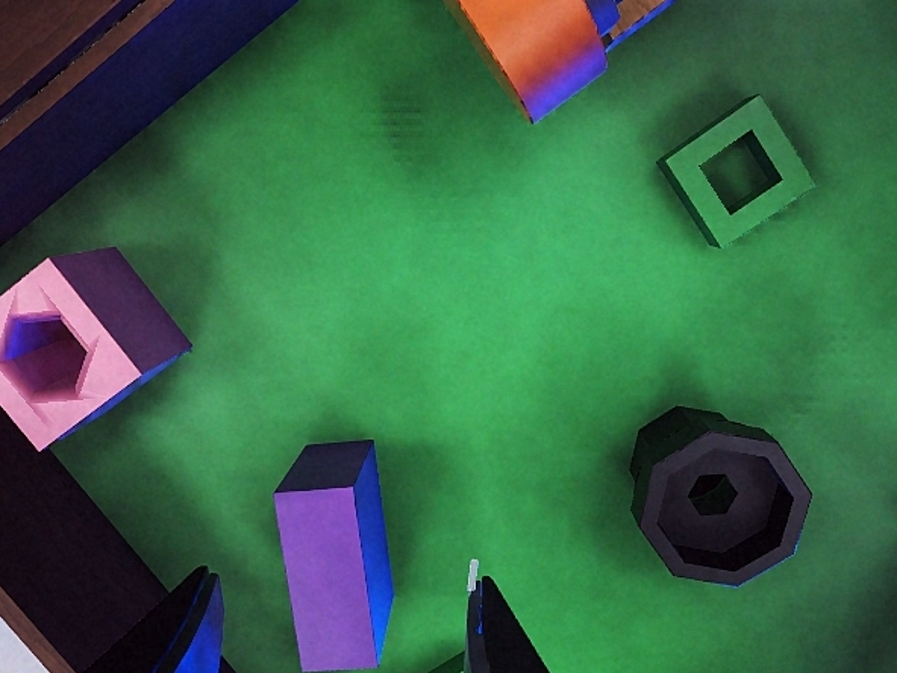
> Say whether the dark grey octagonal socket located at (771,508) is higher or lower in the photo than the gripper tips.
The dark grey octagonal socket located at (771,508) is higher in the photo.
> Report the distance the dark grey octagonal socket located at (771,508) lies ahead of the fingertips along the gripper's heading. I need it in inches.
Approx. 1.4 in.
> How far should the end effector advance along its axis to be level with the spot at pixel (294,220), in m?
Something like 0.072 m.
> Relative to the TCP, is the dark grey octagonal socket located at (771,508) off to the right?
Yes
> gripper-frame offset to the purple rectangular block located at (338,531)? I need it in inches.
Move the gripper 0.2 in left, 0.6 in down and 1.2 in forward.
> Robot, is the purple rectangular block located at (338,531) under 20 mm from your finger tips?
No
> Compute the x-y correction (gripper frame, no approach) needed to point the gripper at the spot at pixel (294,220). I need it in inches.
The alignment correction needed for the spot at pixel (294,220) in the end effector's frame is 0.7 in left and 1.2 in up.
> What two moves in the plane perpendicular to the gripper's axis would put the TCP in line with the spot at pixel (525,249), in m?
In the gripper's own frame, pointing the fingers straight at the spot at pixel (525,249) calls for a shift of 0.029 m right and 0.026 m up.
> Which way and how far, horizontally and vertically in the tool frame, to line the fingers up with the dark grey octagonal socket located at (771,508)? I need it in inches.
The in-plane displacement from the gripper axis to the dark grey octagonal socket located at (771,508) amounts to 2.9 in right and 0.4 in down.
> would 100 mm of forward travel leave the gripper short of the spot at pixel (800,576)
No
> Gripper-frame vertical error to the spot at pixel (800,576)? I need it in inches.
The TCP, moving up or down in the tool frame to center on the spot at pixel (800,576), needs to go 1.6 in down.
